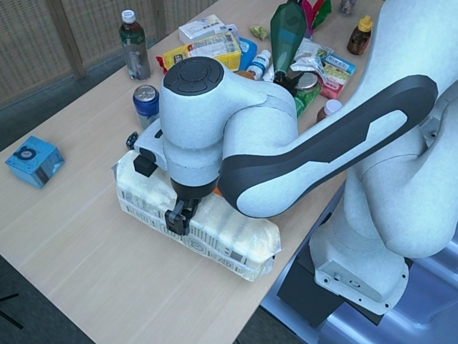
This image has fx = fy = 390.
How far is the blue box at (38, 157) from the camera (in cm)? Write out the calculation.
Physical span ≈ 10.9 cm
Endpoints: (20, 179), (50, 144)
Span in the image = √((50 − 20)² + (179 − 144)²) = 46 px
Depth = focal length × physical span ÷ span in the image = 390 × 10.9 ÷ 46 = 92.4 cm
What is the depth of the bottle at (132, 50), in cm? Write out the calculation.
Physical span ≈ 6.0 cm
Endpoints: (123, 52), (146, 48)
Span in the image = √((146 − 123)² + (52 − 48)²) = 23 px
Depth = focal length × physical span ÷ span in the image = 390 × 6.0 ÷ 23 = 101.7 cm
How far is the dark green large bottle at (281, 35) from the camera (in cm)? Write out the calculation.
Physical span ≈ 9.8 cm
Endpoints: (270, 31), (300, 44)
Span in the image = √((300 − 270)² + (44 − 31)²) = 33 px
Depth = focal length × physical span ÷ span in the image = 390 × 9.8 ÷ 33 = 115.8 cm
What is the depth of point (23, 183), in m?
0.908
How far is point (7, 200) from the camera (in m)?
0.881
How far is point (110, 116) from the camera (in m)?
1.040
